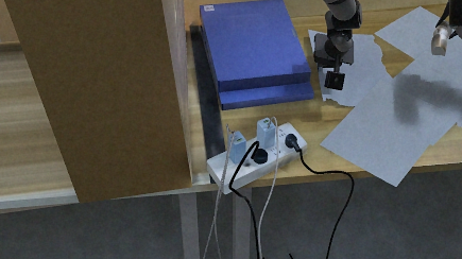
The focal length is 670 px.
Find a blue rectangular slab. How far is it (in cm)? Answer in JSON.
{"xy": [234, 46], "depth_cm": 173.4}
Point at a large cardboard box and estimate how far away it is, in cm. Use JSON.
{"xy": [92, 18], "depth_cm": 111.5}
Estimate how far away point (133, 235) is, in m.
2.226
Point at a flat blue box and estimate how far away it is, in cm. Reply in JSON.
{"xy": [240, 98], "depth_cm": 165.7}
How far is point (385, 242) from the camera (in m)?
2.275
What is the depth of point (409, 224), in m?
2.335
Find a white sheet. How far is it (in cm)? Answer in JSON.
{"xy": [386, 134], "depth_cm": 163.5}
